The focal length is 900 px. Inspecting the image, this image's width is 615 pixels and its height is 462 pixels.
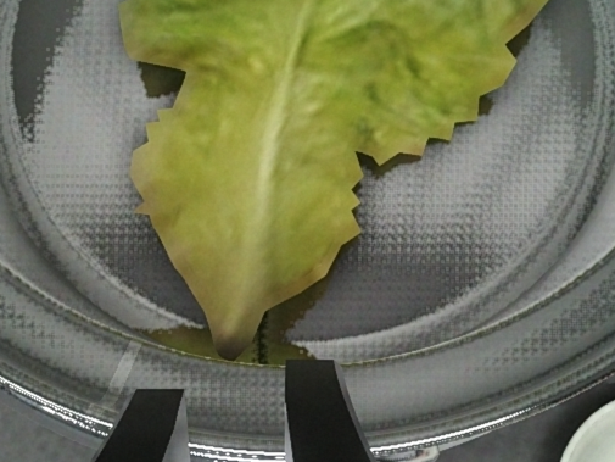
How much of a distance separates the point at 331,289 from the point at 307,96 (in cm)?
5.6

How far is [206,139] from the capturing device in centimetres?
25.5

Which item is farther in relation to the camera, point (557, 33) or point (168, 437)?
point (557, 33)

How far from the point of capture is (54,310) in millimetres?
187

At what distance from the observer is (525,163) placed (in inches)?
10.54

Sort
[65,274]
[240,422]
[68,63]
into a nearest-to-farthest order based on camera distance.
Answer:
1. [240,422]
2. [65,274]
3. [68,63]

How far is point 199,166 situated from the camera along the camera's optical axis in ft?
0.821

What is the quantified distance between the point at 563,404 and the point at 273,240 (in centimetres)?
13.2

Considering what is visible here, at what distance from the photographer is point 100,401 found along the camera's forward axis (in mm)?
177

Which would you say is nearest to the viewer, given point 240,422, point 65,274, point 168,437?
point 168,437

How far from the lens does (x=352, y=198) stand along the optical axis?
25.9 centimetres

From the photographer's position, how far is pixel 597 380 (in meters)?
0.171

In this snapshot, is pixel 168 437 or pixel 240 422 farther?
pixel 240 422

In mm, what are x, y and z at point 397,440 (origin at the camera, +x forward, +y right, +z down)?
(169, 17, 39)

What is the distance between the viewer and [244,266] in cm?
22.8

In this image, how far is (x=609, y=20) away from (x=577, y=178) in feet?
0.169

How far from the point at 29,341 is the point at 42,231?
8.4 centimetres

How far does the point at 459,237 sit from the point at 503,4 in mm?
69

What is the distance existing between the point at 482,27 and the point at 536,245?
2.57 inches

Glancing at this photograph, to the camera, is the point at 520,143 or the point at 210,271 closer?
the point at 210,271

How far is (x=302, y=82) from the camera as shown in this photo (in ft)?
0.854

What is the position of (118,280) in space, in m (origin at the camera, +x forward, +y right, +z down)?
(0.260, -0.055, 0.015)

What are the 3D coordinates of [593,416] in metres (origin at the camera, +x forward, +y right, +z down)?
(0.286, 0.091, 0.059)
